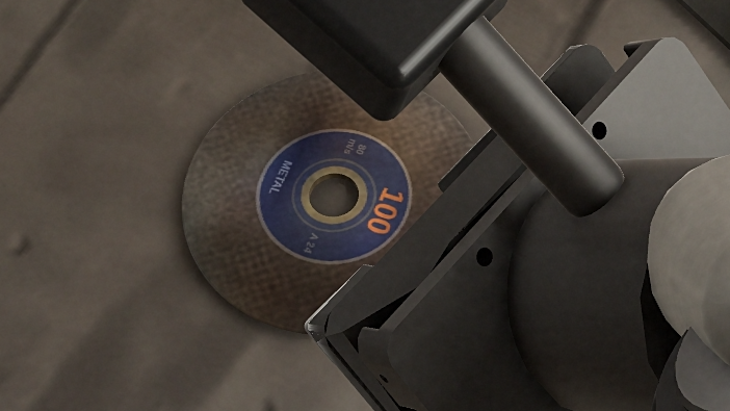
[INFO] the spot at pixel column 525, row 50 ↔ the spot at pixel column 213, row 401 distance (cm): 16.3
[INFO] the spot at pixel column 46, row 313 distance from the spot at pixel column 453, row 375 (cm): 21.6
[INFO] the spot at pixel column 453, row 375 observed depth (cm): 32.9
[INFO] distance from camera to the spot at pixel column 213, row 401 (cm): 49.1
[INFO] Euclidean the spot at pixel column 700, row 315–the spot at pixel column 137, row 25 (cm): 35.5
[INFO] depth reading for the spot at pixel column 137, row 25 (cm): 56.3
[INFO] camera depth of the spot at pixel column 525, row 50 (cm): 54.9
